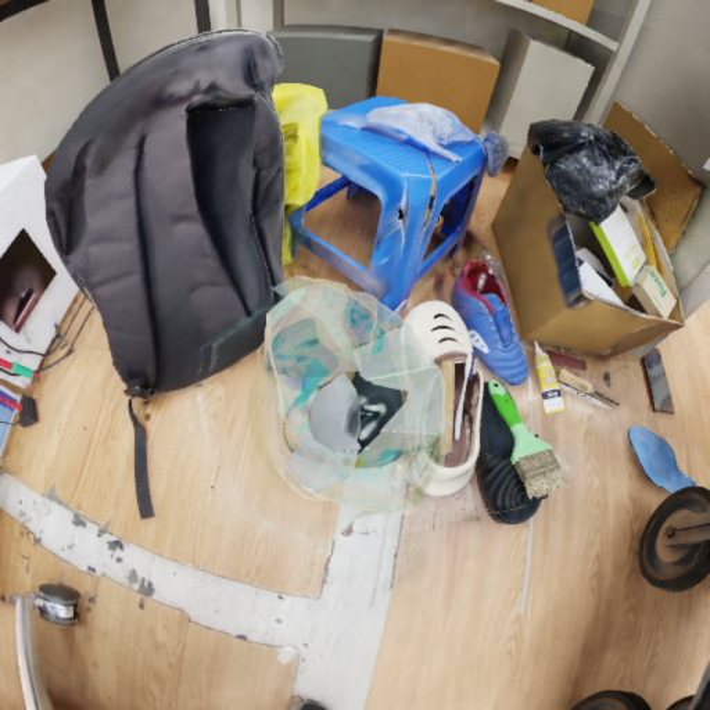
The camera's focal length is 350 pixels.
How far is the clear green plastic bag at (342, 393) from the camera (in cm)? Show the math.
Physical size ≈ 23.2 cm
Edges: (252, 376), (444, 414)
Size in the image = sqrt((444 - 252)^2 + (414 - 376)^2) = 196 px
Distance = focal length * physical size / size in the image = 350 * 23.2 / 196 = 41.4 cm
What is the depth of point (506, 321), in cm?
54.5
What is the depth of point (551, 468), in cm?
38.3
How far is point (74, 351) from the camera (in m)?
0.511
